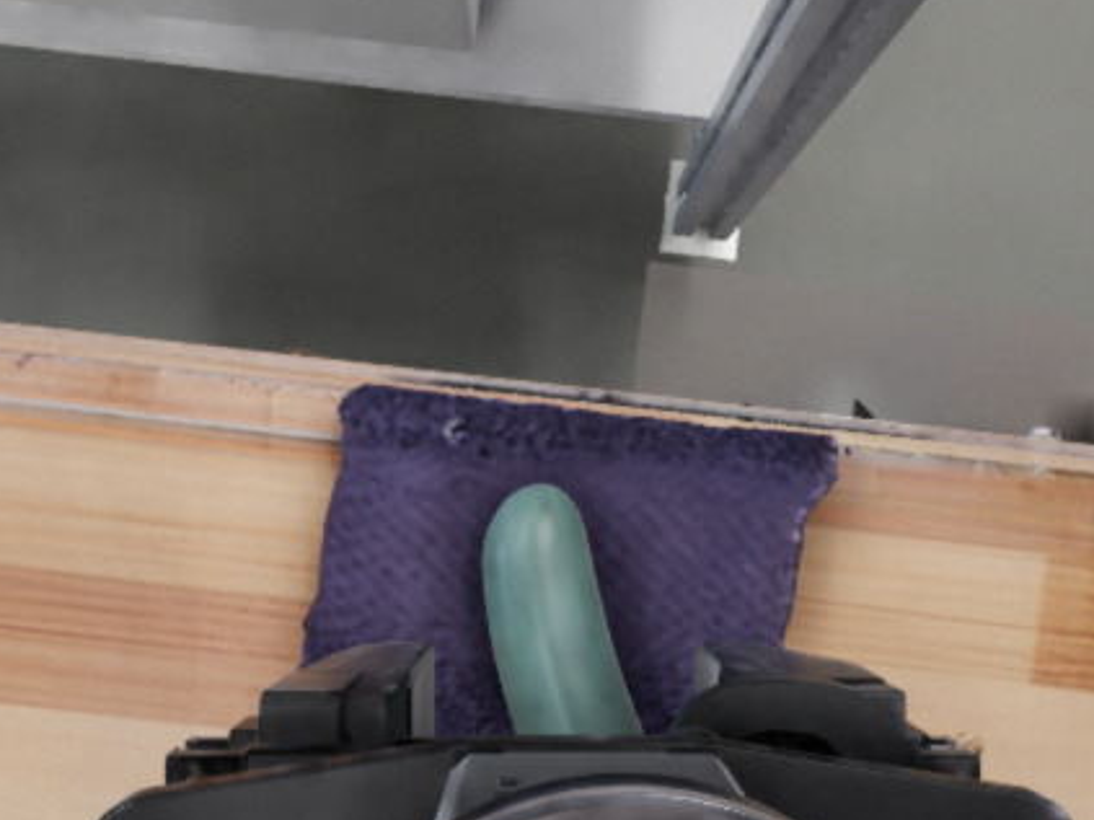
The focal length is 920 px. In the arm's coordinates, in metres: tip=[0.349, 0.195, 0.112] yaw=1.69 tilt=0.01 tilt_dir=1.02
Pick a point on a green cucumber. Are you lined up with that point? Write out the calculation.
Green cucumber: pixel (565, 622)
Spot straight below the gripper: (561, 686)
Gap right in the picture: about 0.001 m
Gap up in the picture: about 0.012 m
Picture right, in the arm's axes = (cos(yaw), sin(yaw)) = (cos(1.69), sin(1.69)) = (-0.119, 0.993)
Picture up, in the arm's axes = (-sin(yaw), cos(yaw)) = (-0.993, -0.119)
Move = gap right * picture right + gap up * picture up = 0.001 * (-0.119, 0.993) + 0.012 * (-0.993, -0.119) = (-0.012, 0.000) m
Goal = tip + move = (0.349, 0.195) + (-0.012, 0.000) = (0.337, 0.195) m
Distance to move = sqrt((-0.012)^2 + 0.000^2) = 0.012 m
Lined up (within 0.02 m)? 0.012 < 0.02, so yes
